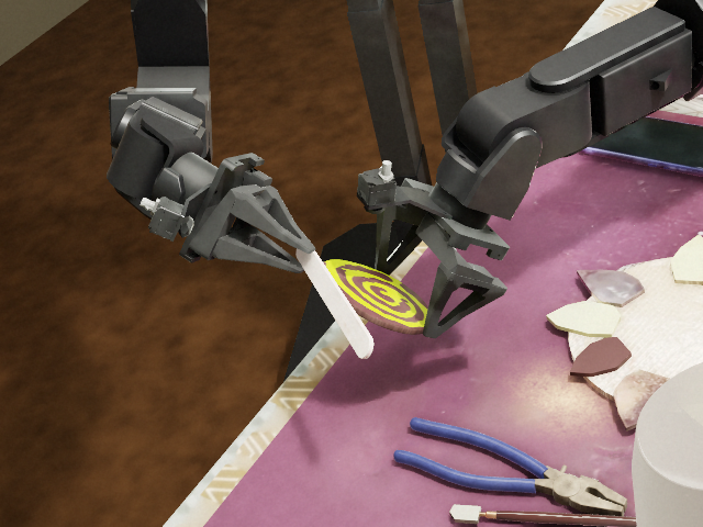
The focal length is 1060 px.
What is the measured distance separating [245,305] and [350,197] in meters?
0.413

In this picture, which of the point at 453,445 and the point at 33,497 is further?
the point at 33,497

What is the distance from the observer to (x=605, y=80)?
897mm

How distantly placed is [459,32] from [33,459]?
4.139ft

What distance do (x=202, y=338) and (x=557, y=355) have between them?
4.530ft

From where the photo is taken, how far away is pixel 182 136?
0.971 meters

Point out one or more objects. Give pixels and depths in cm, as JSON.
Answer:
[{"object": "glass cutter", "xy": [464, 516], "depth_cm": 86.6}, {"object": "pale green petal", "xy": [606, 320], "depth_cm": 99.4}, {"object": "brown petal", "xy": [592, 362], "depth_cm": 95.7}, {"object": "blue handled pliers", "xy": [547, 483], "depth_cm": 86.7}, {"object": "grey petal tile", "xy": [617, 284], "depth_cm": 102.7}, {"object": "white nail file", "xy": [316, 265], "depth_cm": 93.4}]

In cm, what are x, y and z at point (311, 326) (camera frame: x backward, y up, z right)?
(-185.8, -11.1, -7.0)

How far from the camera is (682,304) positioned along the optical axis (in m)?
0.996

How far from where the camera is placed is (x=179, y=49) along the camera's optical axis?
4.135 ft

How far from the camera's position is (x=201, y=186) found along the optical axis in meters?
0.944

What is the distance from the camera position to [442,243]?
2.955ft

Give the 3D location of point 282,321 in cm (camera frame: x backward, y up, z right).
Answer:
(-226.0, -12.3, -14.7)

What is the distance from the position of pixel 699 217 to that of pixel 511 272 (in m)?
0.203

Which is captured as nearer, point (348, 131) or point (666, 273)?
point (666, 273)

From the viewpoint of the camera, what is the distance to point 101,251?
8.534ft

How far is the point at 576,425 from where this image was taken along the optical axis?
0.924m
